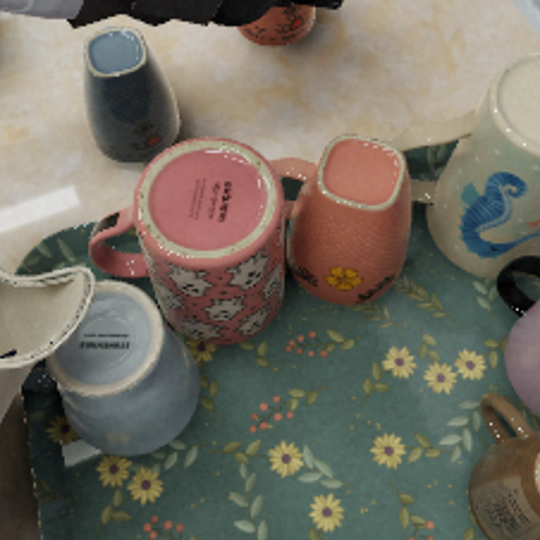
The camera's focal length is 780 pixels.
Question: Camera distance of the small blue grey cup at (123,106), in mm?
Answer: ~536 millimetres

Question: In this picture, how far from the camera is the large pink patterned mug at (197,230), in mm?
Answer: ~431 millimetres

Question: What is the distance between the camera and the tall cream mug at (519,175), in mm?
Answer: ~446 millimetres

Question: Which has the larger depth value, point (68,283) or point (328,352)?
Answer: Point (328,352)

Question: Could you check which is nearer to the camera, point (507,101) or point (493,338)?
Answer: Point (507,101)

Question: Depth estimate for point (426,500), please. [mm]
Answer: ~487 millimetres

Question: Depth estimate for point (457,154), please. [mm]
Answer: ~497 millimetres

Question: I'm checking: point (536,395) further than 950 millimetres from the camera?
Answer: No

